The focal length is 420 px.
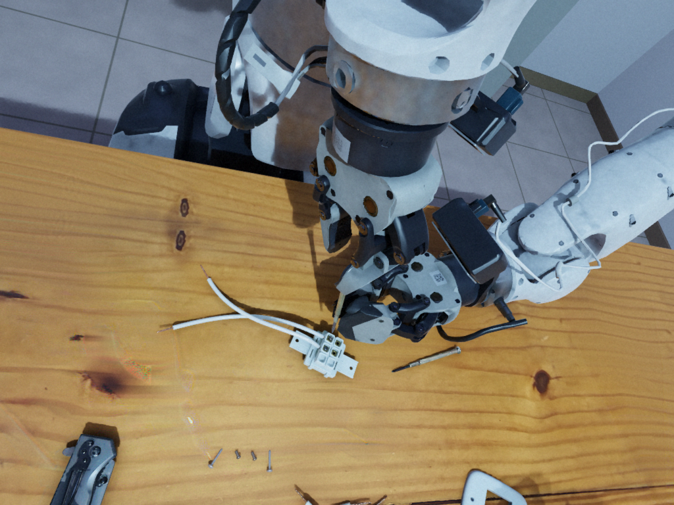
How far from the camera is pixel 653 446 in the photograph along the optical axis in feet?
1.93

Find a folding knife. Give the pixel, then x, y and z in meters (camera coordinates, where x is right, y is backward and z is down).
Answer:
[85,477], at (-0.199, -0.330, 0.178)

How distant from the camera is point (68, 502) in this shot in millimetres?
320

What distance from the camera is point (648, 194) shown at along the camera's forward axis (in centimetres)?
42.7

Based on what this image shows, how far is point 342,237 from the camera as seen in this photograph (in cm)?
32.5

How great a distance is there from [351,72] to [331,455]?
371 millimetres

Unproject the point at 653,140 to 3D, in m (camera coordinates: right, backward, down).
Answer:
(0.345, -0.456, -0.123)

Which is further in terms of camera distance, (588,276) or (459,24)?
(588,276)

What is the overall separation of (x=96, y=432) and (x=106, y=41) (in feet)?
5.18

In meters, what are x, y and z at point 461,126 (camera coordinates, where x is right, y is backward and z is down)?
(0.085, -0.285, -0.086)

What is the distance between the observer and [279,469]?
15.60 inches

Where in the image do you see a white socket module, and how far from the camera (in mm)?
[317,353], 440 mm

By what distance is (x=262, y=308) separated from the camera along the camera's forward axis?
0.46m

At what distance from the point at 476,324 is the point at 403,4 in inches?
18.26

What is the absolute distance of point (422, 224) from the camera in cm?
24.9

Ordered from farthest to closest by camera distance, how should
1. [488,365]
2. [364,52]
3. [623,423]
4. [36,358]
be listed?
[623,423] → [488,365] → [36,358] → [364,52]

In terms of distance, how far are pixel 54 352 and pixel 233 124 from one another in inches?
11.74

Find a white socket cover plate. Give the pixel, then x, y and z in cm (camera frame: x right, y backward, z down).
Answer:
[481, 481], at (15.9, -46.1, 25.3)

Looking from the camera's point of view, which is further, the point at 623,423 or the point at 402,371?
the point at 623,423

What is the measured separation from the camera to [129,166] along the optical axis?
47.7cm
